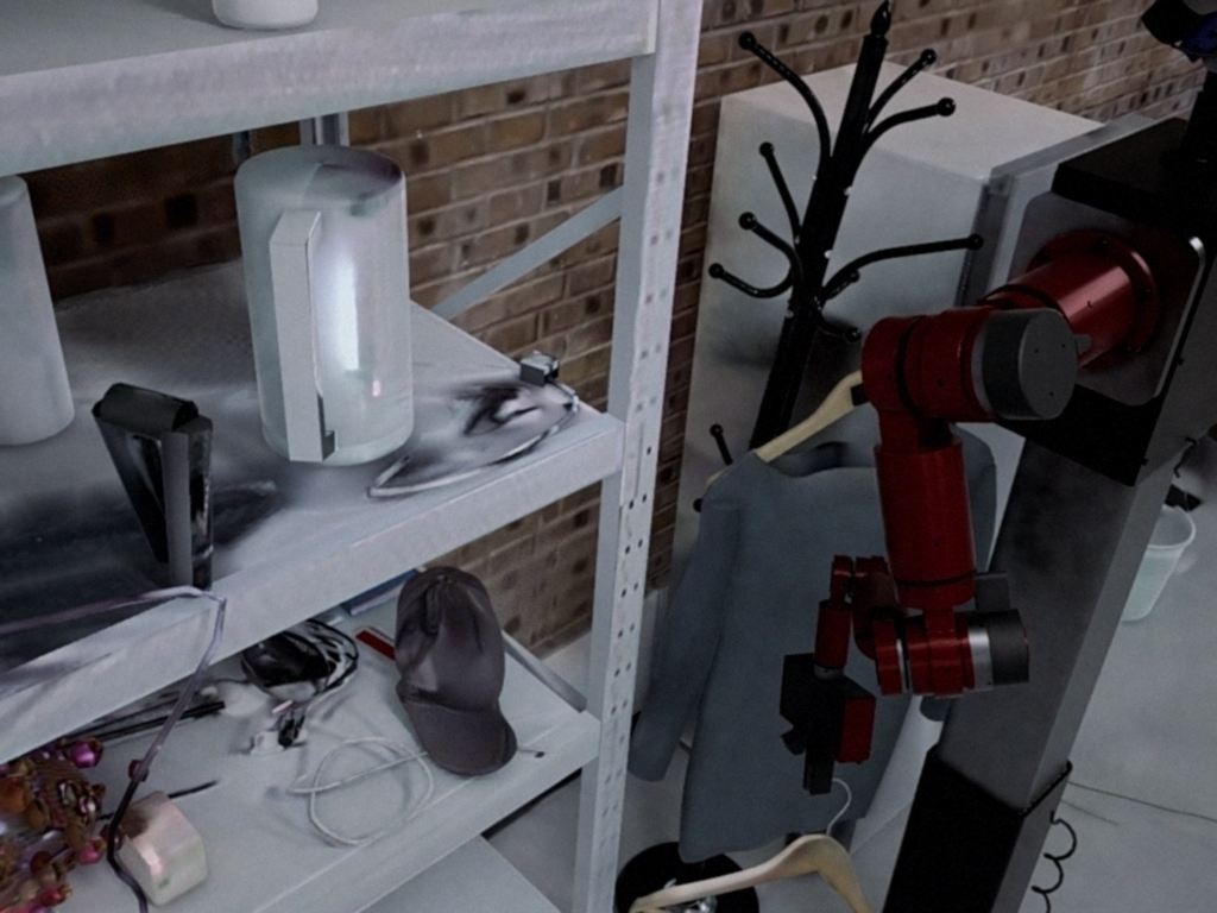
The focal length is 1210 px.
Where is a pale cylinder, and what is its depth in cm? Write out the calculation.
Location: (333, 319)
Endpoints: (317, 145), (338, 465)
Span in the image = sqrt((338 - 317)**2 + (465 - 145)**2) = 321 px
Actual span ~ 28.7 cm
Depth = focal length * actual span / span in the image = 1210 * 28.7 / 321 = 108.2 cm
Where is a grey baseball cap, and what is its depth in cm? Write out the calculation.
Location: (455, 604)
Endpoints: (436, 565), (464, 776)
Span in the image = sqrt((464 - 436)**2 + (776 - 565)**2) = 213 px
Actual span ~ 25.6 cm
Depth = focal length * actual span / span in the image = 1210 * 25.6 / 213 = 145.4 cm
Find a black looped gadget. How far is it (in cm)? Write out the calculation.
Location: (294, 678)
Endpoints: (254, 685), (321, 651)
Span in the image = sqrt((321 - 254)**2 + (685 - 651)**2) = 75 px
Actual span ~ 8.9 cm
Depth = focal length * actual span / span in the image = 1210 * 8.9 / 75 = 143.6 cm
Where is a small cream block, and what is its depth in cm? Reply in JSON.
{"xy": [156, 837], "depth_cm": 119.1}
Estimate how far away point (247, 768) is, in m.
1.360
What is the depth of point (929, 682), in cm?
120.6
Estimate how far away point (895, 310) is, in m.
1.968
